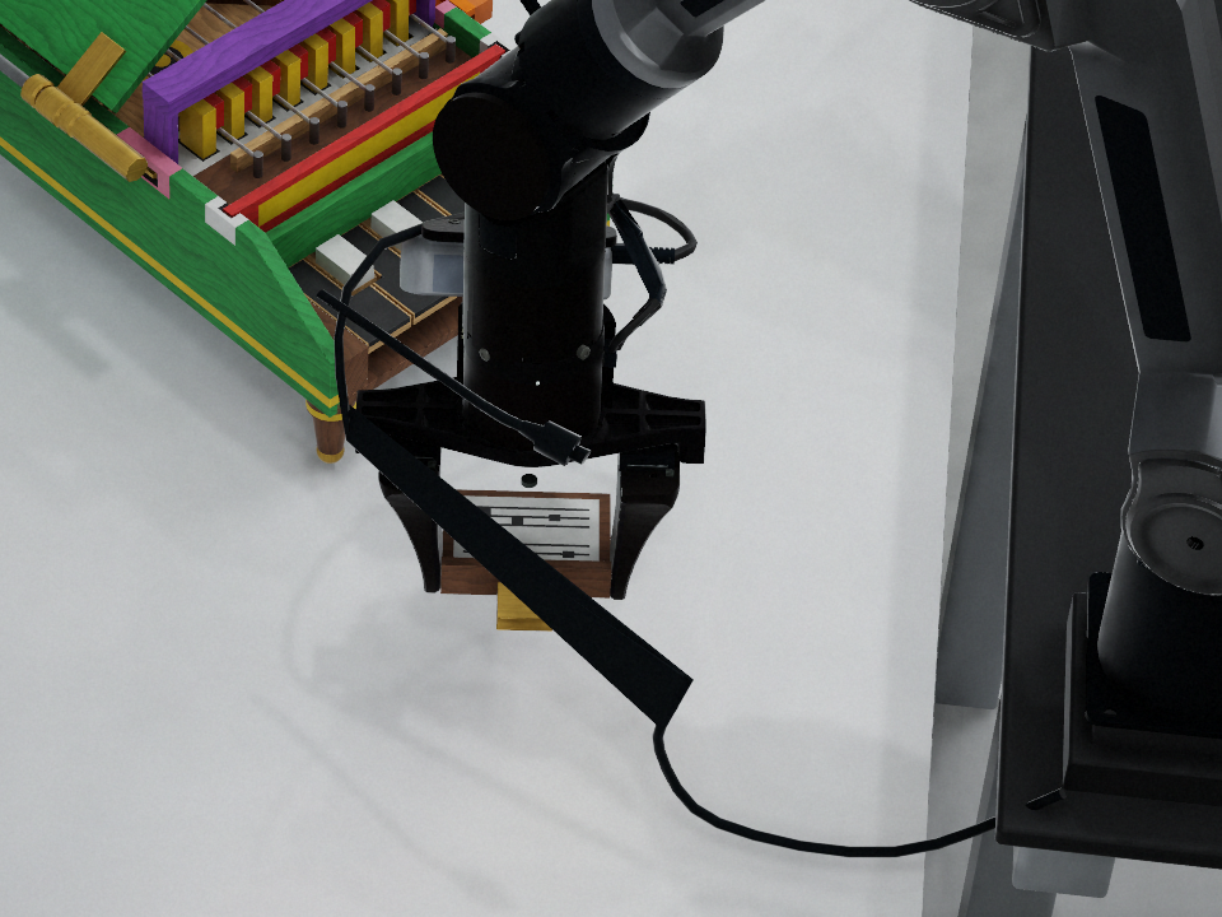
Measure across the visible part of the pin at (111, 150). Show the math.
True size ≈ 4.0 cm
Edges: (75, 121), (142, 174)
Size in the image = √((142 - 75)² + (174 - 121)²) = 85 px
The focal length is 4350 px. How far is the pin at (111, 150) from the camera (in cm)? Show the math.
Depth = focal length × true size / size in the image = 4350 × 4.0 / 85 = 204.7 cm
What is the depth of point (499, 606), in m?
1.834
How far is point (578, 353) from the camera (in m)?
1.756
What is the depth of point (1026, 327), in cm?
196.9
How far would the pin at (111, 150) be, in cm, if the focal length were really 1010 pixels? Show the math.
Depth = focal length × true size / size in the image = 1010 × 4.0 / 85 = 47.5 cm
